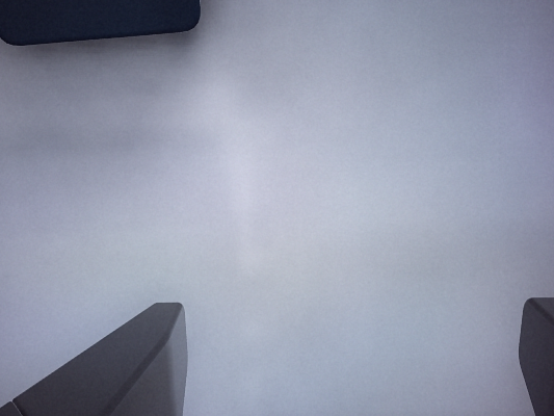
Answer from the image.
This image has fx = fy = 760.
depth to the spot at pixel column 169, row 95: 13.4 cm
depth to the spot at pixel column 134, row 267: 14.6 cm
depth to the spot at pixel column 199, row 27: 13.0 cm
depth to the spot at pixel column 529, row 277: 15.5 cm
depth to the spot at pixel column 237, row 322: 15.2 cm
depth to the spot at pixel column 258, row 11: 13.0 cm
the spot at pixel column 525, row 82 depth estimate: 14.0 cm
